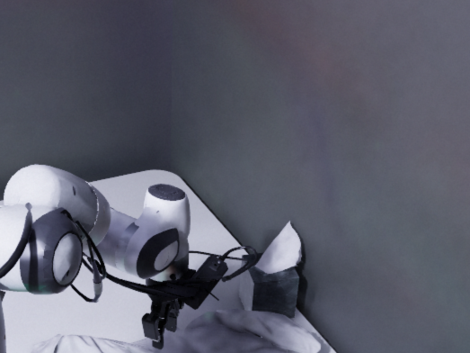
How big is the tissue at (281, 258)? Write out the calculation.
Physical size: about 10.9 cm
Edges: (270, 273), (299, 237)
Size in pixels = sqrt((299 - 270)^2 + (273 - 237)^2) = 46 px
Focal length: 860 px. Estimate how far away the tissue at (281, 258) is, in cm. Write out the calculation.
Distance = focal length * physical size / size in pixels = 860 * 10.9 / 46 = 203.8 cm
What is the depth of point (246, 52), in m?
2.06
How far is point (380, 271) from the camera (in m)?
1.77
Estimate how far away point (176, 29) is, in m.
2.39
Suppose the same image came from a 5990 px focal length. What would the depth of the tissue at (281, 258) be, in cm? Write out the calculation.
Distance = focal length * physical size / size in pixels = 5990 * 10.9 / 46 = 1419.4 cm
